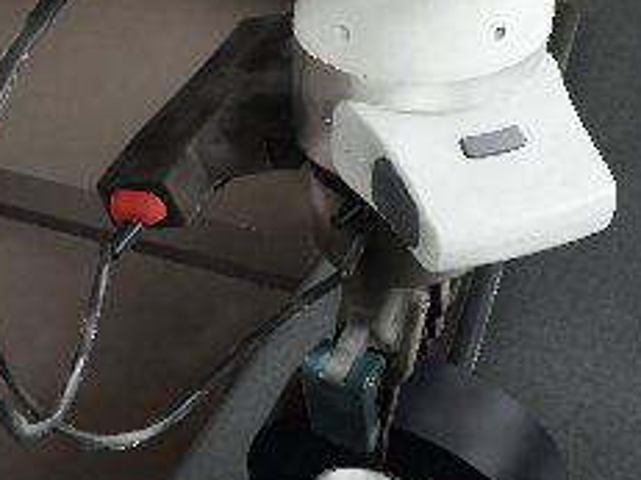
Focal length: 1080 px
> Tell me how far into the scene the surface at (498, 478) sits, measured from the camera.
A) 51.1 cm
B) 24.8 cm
A
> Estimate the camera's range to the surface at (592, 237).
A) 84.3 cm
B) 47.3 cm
A
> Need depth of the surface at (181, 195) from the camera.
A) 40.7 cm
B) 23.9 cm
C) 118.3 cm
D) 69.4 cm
A
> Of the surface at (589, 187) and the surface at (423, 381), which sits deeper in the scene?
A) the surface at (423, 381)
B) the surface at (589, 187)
A
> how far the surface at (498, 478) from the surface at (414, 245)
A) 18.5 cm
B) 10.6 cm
A
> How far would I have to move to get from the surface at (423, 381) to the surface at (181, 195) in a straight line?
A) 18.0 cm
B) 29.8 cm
A
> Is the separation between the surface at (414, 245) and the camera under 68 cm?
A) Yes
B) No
A
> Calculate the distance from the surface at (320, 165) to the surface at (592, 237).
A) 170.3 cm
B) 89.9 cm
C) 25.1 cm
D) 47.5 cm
D
